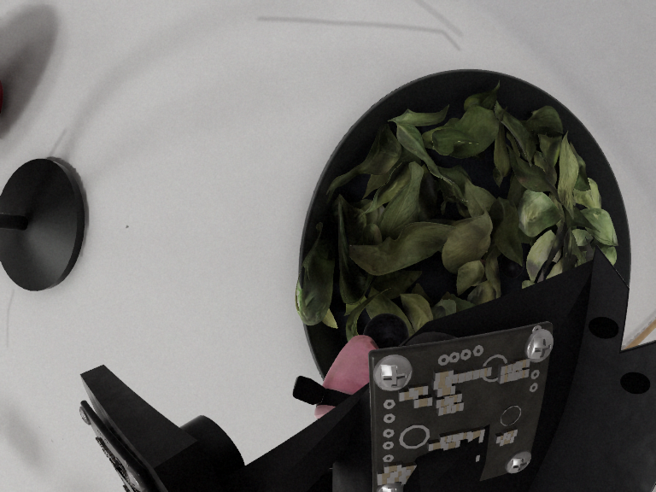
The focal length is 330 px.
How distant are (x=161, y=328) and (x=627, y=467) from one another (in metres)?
0.198

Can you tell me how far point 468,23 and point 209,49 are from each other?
17.5 centimetres

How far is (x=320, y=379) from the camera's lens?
0.176 m

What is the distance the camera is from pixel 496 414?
0.031 meters

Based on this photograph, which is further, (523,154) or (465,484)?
(523,154)

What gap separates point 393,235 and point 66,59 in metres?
0.254

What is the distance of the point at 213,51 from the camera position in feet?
0.555

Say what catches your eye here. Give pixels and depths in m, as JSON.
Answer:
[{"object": "loose leaf", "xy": [413, 236], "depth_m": 0.166}]

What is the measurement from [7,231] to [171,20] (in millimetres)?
173

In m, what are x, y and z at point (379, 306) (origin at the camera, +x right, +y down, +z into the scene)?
(0.027, 0.031, 0.170)

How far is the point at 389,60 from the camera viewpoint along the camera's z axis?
0.179 m

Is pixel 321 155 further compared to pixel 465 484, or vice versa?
pixel 321 155

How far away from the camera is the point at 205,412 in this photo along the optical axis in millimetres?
170

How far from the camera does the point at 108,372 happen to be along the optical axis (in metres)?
0.048

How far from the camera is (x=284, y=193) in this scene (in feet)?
0.570

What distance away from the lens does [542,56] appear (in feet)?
0.592

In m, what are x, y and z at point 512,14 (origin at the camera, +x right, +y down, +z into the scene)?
(0.128, -0.160, 0.167)
